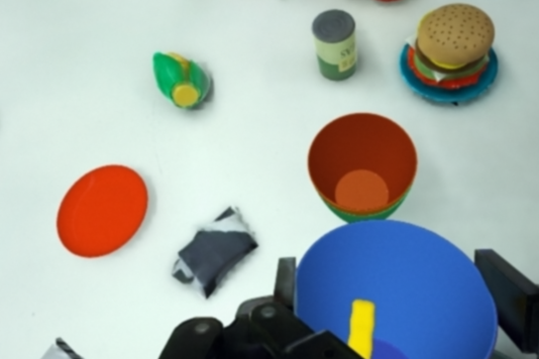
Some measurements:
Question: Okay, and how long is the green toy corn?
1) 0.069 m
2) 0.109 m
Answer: 1)

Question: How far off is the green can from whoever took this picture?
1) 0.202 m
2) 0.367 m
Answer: 2)

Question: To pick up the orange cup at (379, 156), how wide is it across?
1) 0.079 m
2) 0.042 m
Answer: 1)

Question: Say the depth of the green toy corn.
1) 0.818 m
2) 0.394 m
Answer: 2)

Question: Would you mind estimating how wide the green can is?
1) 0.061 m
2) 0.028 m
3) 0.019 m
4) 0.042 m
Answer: 4)

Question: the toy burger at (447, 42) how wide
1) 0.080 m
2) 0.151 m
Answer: 1)

